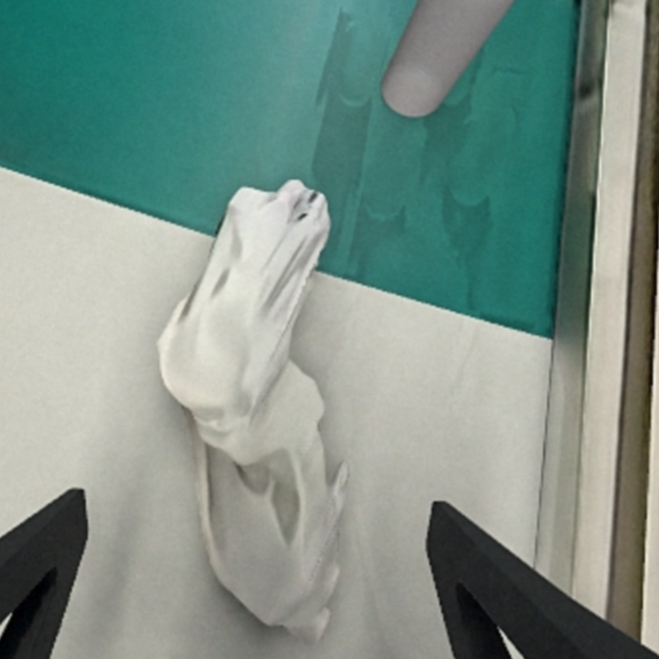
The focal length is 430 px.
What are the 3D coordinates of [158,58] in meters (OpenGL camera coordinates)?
(-0.084, 0.133, -0.181)

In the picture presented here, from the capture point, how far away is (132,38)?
0.588ft

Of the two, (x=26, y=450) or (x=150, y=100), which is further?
(x=150, y=100)

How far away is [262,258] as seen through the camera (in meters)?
0.16

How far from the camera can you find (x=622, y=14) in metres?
0.20

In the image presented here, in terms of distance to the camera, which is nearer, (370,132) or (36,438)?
(36,438)

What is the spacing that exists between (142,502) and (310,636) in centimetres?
7.5

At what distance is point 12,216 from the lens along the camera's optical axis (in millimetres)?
163

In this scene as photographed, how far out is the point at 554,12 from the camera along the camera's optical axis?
0.22m

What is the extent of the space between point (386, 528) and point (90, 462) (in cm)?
11.7

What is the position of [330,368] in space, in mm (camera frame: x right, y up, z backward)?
(-1, -14, -184)

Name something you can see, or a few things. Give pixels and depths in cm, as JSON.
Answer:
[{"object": "white cloth", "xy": [294, 554], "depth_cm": 15.4}, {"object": "bottle", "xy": [468, 14], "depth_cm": 14.0}]

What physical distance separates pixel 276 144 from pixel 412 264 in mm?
83

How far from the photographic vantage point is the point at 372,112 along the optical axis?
0.652ft

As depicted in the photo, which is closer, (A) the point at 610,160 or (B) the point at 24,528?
(B) the point at 24,528

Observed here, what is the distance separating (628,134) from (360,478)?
18.2 cm

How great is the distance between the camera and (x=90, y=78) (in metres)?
0.17

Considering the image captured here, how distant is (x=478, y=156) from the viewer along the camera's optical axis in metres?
0.21
